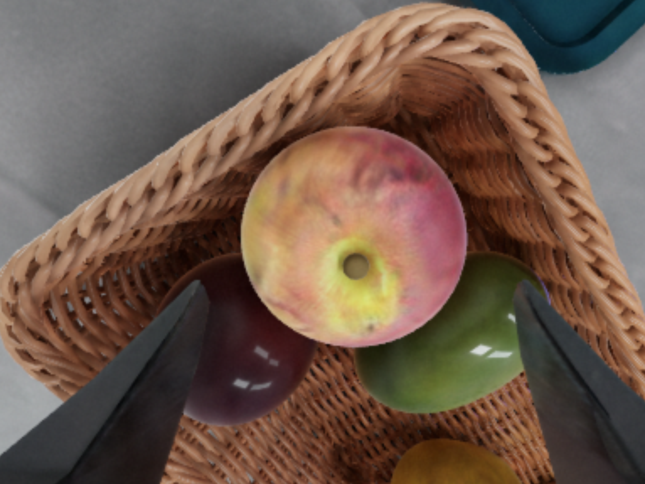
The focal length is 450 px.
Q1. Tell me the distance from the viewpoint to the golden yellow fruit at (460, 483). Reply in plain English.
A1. It's roughly 20.7 centimetres from the lens.

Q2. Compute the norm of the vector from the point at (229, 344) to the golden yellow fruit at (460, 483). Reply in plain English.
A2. Around 12.8 centimetres.

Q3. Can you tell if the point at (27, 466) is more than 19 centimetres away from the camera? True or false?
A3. False.

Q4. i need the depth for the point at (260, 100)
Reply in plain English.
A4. The point at (260, 100) sits about 12.3 centimetres away.

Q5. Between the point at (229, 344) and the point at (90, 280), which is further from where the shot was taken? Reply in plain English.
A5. The point at (90, 280) is the farther one.

